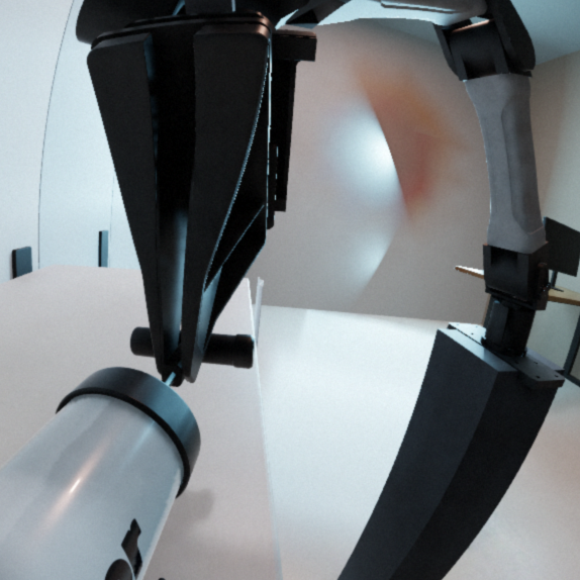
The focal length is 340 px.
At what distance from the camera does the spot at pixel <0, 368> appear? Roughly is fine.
Its depth is about 18 cm.

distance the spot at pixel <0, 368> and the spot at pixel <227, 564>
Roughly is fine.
Close to 22 cm.

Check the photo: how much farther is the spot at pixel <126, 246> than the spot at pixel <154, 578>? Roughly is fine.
Something like 98 cm.

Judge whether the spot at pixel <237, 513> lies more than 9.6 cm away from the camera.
Yes

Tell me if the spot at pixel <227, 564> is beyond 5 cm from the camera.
Yes

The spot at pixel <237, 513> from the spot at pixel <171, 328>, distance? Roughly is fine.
I get 8 cm.

